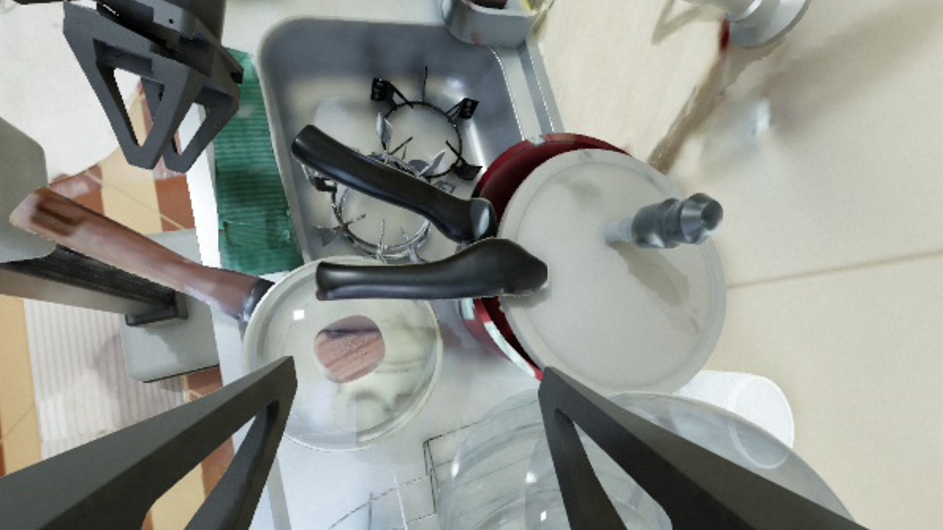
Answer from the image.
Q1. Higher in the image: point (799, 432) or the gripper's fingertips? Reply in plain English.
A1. The gripper's fingertips are higher in the image.

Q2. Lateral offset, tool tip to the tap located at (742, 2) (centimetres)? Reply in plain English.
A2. The left/right gap between the gripper fingers and the tap located at (742, 2) measures 25.6 cm right.

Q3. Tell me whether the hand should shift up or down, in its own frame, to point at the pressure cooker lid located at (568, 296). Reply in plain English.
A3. To aim directly at the pressure cooker lid located at (568, 296), the end effector must shift, in its own frame, down.

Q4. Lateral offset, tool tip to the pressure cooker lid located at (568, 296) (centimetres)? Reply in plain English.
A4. The left/right gap between the gripper fingers and the pressure cooker lid located at (568, 296) measures 12.6 cm right.

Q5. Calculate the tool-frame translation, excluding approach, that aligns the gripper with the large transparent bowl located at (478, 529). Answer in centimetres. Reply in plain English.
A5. Aligning the claw with the large transparent bowl located at (478, 529) in the gripper frame takes 3.8 cm right and 18.6 cm down.

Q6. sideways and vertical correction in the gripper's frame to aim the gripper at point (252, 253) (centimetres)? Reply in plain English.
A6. Aligning the claw with point (252, 253) in the gripper's frame takes 20.4 cm left and 5.4 cm down.

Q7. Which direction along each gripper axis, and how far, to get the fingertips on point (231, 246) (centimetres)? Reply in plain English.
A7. In the end effector's own frame, reaching point (231, 246) takes a move of 22.4 cm left, 4.4 cm down and 27.0 cm forward.

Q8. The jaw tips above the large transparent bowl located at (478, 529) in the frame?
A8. Yes.

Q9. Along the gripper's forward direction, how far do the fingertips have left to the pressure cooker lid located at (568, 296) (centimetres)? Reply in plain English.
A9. To be level with the pressure cooker lid located at (568, 296), the gripper must still advance 15.7 cm.

